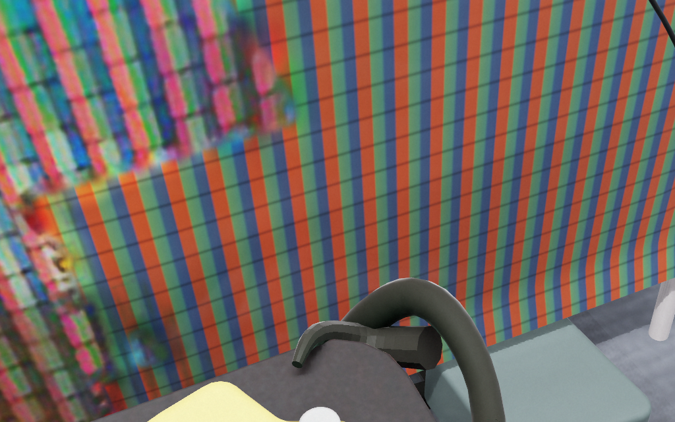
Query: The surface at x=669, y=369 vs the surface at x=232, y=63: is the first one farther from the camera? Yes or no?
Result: Yes.
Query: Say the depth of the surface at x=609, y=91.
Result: 90.6 centimeters.
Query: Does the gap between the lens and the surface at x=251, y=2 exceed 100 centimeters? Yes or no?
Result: No.
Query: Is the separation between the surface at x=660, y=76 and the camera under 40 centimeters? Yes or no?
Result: No.
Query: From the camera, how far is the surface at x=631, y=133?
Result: 96.3 centimeters.
